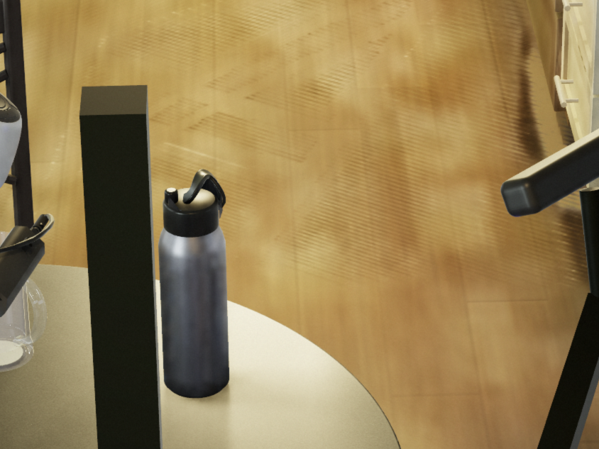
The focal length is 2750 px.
The grey water bottle at x=193, y=346 nearer to the lens than the spot at pixel x=18, y=67?
yes
What's the depth of the spot at pixel x=7, y=410 in this frame in meters?
3.30 metres
How far away does the spot at pixel x=205, y=237 sit from the point where this was shot in meters?
3.22 metres
Is it the case that the spot at pixel x=4, y=444 lies farther from the camera than the spot at pixel x=474, y=433?
no
